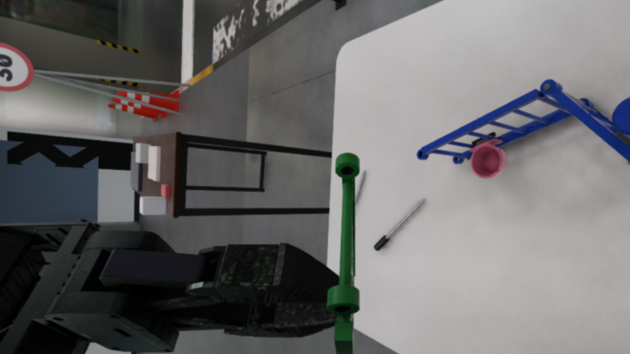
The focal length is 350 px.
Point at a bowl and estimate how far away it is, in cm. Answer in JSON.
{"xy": [482, 155], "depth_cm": 45.7}
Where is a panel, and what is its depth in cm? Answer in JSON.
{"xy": [347, 166], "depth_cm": 20.3}
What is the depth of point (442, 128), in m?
0.548
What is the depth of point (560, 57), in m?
0.417
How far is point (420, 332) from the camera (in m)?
0.584
